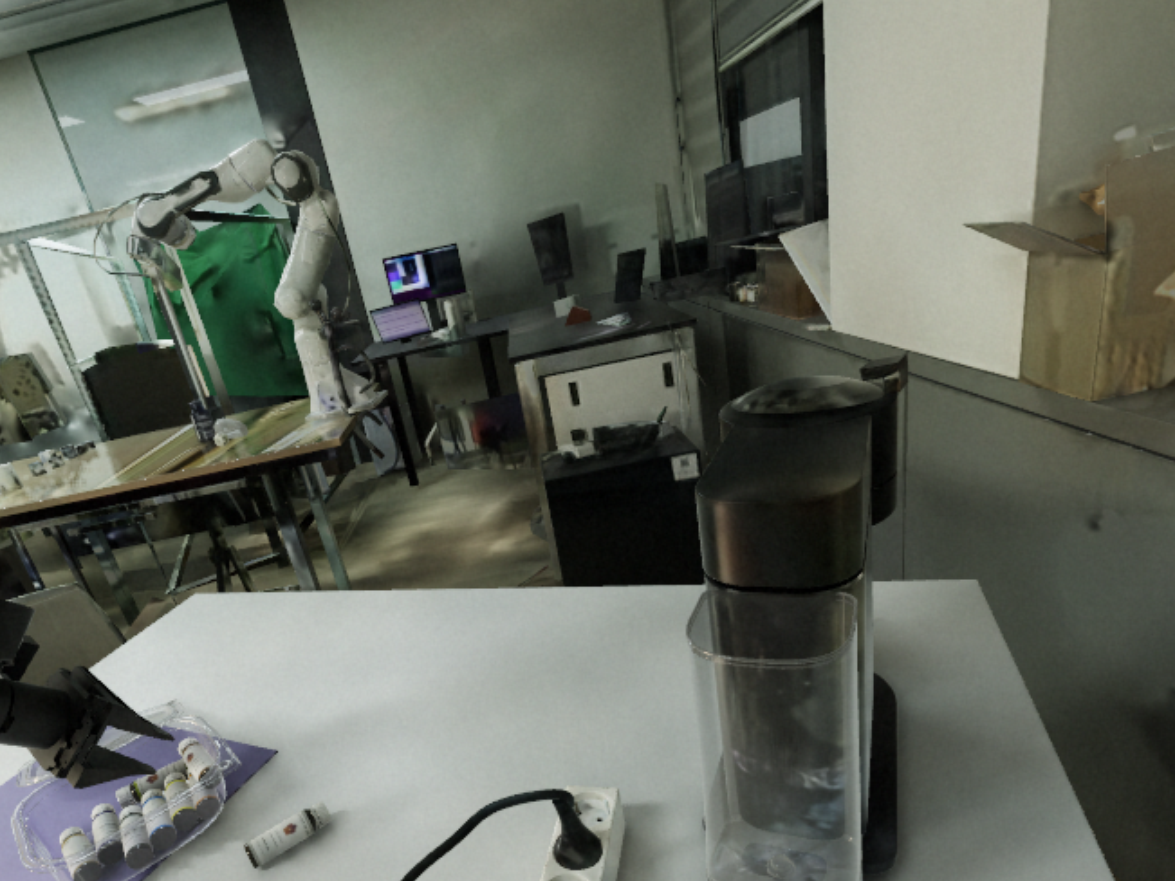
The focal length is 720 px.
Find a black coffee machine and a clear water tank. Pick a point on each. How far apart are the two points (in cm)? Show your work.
Black coffee machine: pixel (796, 533), depth ≈ 43.4 cm
Clear water tank: pixel (764, 768), depth ≈ 42.5 cm
Difference across the image ≈ 14.0 cm
Depth difference = 43.4 - 42.5 = 0.9 cm
Total distance = √(difference across the image² + depth difference²) = √(14.0² + 0.9²) = 14.0 cm
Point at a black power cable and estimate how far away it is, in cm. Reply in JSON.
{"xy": [439, 849], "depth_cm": 49.0}
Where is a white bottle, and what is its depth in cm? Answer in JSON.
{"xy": [266, 847], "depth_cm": 65.3}
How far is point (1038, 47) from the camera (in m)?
1.079
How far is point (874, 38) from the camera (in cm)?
149.0
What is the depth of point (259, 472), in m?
1.997
